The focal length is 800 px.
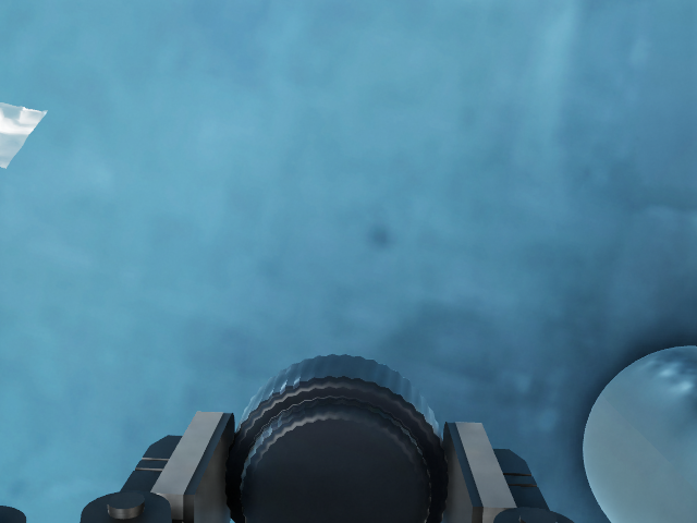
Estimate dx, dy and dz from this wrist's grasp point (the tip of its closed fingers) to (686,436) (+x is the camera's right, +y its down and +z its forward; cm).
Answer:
(8.3, 0.1, 3.9)

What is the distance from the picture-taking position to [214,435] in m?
0.140

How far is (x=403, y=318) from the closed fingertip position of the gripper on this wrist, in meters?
0.090

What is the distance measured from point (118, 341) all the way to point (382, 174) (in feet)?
0.304

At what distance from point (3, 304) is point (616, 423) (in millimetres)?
178

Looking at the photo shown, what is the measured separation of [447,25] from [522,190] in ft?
0.167

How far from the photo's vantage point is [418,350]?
0.238 m

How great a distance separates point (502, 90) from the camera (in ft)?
0.740

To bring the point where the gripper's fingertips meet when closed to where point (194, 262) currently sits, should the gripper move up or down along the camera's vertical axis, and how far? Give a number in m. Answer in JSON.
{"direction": "up", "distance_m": 0.040}

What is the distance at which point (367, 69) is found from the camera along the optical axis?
0.737ft

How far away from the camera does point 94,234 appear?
0.763ft

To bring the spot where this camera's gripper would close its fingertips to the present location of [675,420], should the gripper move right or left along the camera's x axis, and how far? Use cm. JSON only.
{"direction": "right", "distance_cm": 8.3}

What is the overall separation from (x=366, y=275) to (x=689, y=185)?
0.096m

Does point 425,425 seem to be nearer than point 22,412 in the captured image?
Yes

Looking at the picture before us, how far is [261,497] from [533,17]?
151 mm

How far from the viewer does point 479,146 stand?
228mm

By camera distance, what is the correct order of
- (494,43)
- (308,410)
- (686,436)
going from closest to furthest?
(308,410) < (686,436) < (494,43)

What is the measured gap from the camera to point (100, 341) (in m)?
0.238

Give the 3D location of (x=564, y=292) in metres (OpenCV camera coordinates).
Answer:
(0.063, 0.009, 0.235)

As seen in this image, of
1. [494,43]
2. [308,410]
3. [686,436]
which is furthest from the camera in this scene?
[494,43]

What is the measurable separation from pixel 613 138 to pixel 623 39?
2.7cm

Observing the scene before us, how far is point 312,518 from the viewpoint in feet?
0.466

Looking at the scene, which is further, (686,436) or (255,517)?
(686,436)

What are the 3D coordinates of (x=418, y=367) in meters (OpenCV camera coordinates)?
(0.021, 0.032, 0.239)

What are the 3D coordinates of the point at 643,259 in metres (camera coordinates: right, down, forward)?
(0.086, 0.000, 0.233)

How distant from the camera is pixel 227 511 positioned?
0.150m

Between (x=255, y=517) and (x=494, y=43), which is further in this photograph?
(x=494, y=43)
